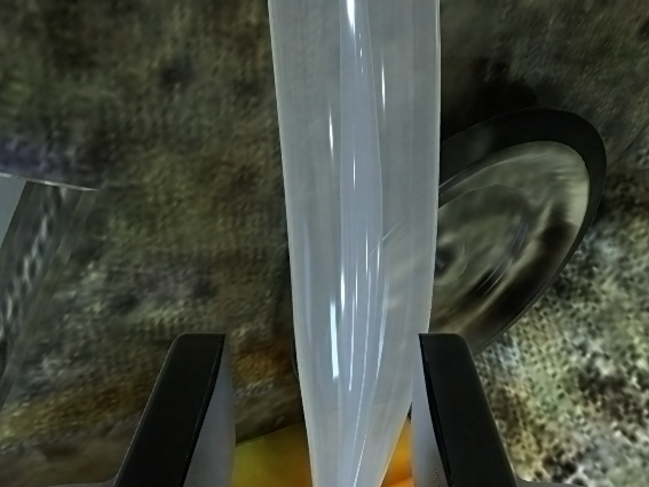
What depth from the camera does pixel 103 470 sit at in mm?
136

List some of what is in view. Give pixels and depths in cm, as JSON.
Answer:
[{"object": "translucent utensil", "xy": [358, 249], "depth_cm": 8.0}]

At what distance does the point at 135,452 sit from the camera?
0.064 meters

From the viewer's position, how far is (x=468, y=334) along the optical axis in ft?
0.542

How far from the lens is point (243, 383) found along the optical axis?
0.469 ft

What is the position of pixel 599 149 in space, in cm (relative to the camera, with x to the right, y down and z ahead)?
(5.8, -2.0, 13.4)

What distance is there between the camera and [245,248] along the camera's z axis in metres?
0.114

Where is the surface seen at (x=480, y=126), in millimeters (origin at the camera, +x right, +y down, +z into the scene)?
(27, -20, 110)

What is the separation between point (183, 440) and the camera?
0.215 feet

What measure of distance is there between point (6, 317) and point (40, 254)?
0.016 meters

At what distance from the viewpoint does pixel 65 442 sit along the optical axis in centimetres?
12.4

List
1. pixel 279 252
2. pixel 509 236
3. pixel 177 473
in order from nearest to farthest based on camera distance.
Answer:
1. pixel 177 473
2. pixel 279 252
3. pixel 509 236

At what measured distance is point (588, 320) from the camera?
6.58 inches

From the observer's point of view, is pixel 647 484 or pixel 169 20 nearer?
pixel 169 20

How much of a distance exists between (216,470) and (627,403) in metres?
0.121

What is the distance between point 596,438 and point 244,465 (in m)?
0.090

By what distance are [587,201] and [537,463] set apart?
0.075 metres

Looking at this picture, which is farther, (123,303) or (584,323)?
(584,323)
